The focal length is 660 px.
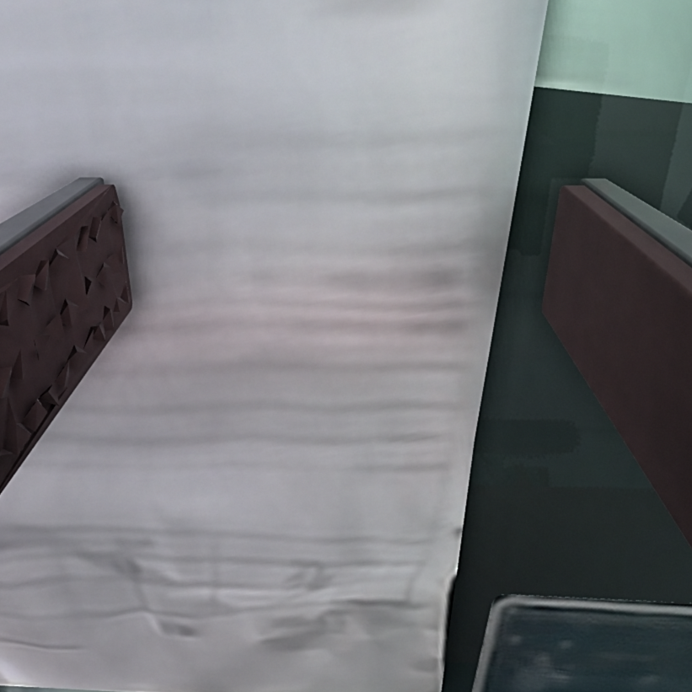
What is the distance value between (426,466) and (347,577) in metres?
0.032

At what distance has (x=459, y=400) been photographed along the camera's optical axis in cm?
11.6

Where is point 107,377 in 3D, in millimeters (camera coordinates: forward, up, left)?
(110, -5, 40)

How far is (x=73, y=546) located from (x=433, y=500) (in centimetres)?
7.3

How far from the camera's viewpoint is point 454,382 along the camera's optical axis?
0.373 ft

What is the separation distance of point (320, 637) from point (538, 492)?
0.057 m

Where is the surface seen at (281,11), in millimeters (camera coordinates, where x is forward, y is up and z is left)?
(83, 43, 8)

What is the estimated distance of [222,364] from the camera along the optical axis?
0.362 ft

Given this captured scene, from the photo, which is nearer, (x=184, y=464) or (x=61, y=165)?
(x=61, y=165)

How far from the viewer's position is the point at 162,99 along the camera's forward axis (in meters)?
0.088

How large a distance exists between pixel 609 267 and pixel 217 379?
6.5cm

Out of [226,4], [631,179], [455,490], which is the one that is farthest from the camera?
[455,490]

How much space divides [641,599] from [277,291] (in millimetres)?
108

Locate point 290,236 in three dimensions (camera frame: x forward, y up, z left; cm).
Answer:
(10.0, 1.7, 0.9)

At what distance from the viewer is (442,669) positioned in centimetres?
14.9

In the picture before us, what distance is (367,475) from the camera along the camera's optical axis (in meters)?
0.122

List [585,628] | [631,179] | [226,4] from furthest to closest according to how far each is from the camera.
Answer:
[585,628] → [631,179] → [226,4]

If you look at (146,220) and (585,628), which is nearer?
(146,220)

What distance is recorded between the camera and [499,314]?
116mm

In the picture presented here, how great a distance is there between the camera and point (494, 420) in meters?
0.126

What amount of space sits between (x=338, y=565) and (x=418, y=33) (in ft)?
0.325

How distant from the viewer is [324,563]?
134 millimetres
